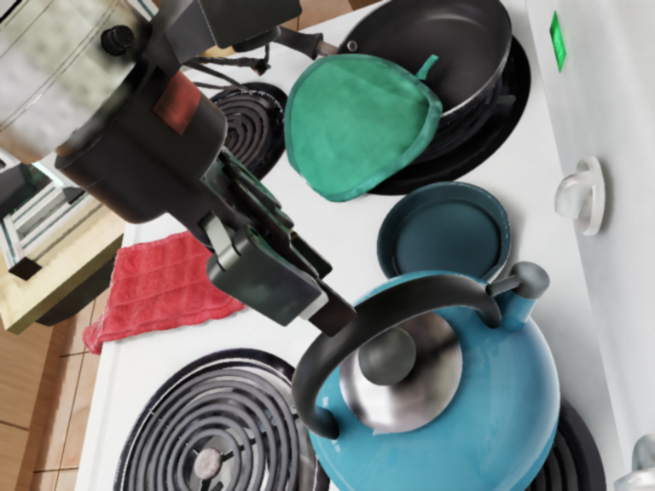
[request] Nearer to camera: the stove knob near (575,199), or the green cloth near (337,117)?
[reply] the stove knob
[request] In this photo, does pixel (37,292) lie less than 98 inches from the point the shot was taken from? Return a boolean.
[reply] true
[request] what depth is pixel (553,3) at
[reply] 18.9 inches
[request] If I drew a straight line from the green cloth near (337,117) to the stove knob near (575,199), how long would it be?
[reply] 14.5 inches
[request] In three-dimensional space, how far apart are pixel (330,344) and pixel (71,283)?
[reply] 33.7 inches
[request] Tell me which of pixel (330,344) and pixel (202,465) is more distant from the lens.
[reply] pixel (202,465)
[request] Please tell me the depth of pixel (71,283) as seen from the camera.
[reply] 44.3 inches
[request] Are the camera and pixel (517,456) separated by more than 9 inches? Return a boolean.
[reply] true
